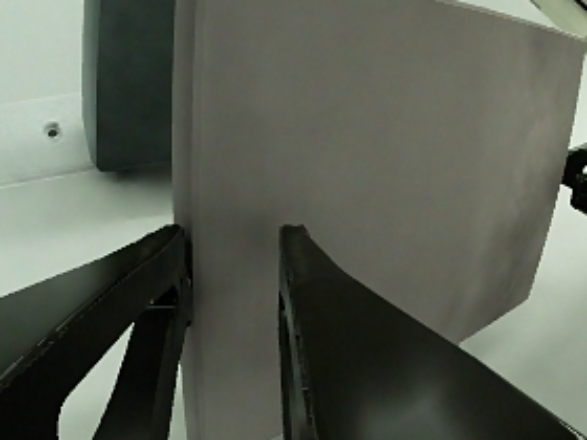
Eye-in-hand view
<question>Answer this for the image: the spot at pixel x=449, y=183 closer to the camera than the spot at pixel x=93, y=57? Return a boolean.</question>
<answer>True</answer>
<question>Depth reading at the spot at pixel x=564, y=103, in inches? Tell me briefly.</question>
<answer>Roughly 7 inches from the viewpoint.</answer>
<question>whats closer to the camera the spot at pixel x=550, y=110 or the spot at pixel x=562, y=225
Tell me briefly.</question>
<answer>The closer one is the spot at pixel x=550, y=110.</answer>
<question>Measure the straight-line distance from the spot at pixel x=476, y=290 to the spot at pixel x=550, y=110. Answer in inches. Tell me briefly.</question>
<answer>~3 inches</answer>
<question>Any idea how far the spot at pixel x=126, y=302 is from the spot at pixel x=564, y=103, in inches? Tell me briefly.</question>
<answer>~7 inches</answer>
